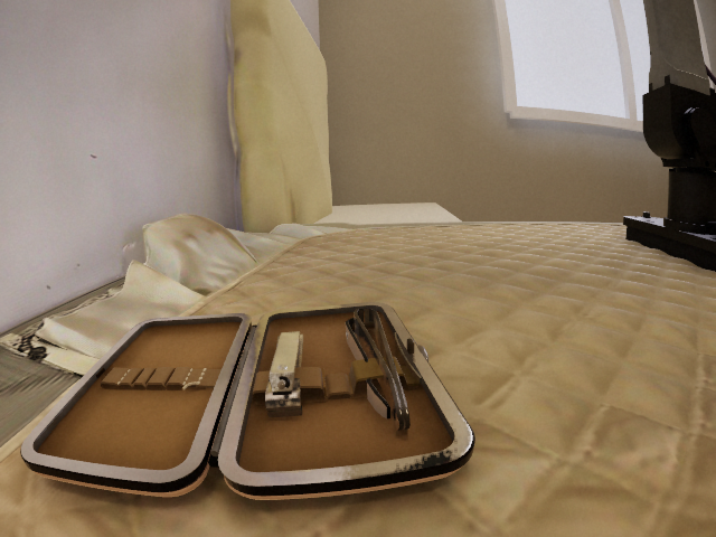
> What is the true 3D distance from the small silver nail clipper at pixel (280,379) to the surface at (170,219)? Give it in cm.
30.4
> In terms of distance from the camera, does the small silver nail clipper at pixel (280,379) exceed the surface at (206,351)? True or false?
False.
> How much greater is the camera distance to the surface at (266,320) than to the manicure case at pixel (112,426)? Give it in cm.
6.9
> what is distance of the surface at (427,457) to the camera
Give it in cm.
7.0
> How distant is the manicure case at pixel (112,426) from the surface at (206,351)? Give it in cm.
5.5
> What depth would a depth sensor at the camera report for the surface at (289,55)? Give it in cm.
64.8
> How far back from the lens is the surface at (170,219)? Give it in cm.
33.5
